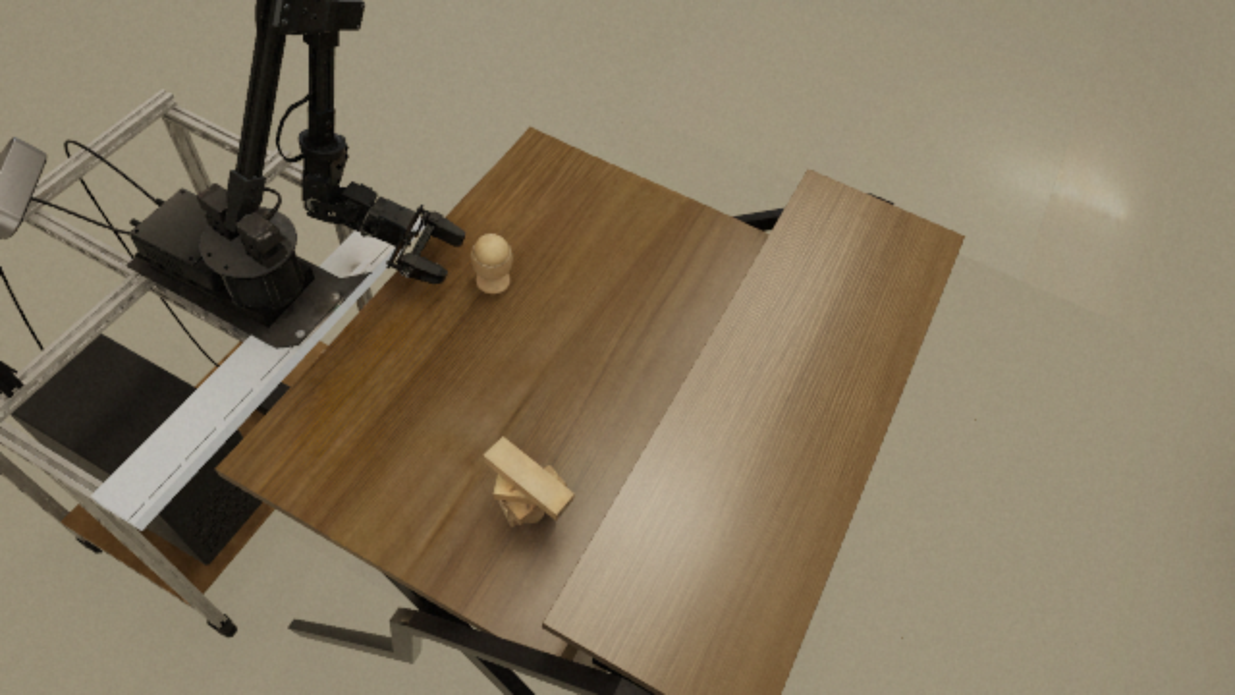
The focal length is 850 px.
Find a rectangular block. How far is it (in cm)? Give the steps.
Location: (564, 497)
Opposite edges: (492, 447), (567, 508)
Apparent size = sqrt((567 - 492)^2 + (508 - 447)^2) = 97 px
Real size: about 9.7 cm
Distance from the camera = focal length * real size / apparent size = 850 * 9.7 / 97 = 85.0 cm
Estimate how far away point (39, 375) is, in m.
0.963
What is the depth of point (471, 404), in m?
0.972
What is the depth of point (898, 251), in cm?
97.9
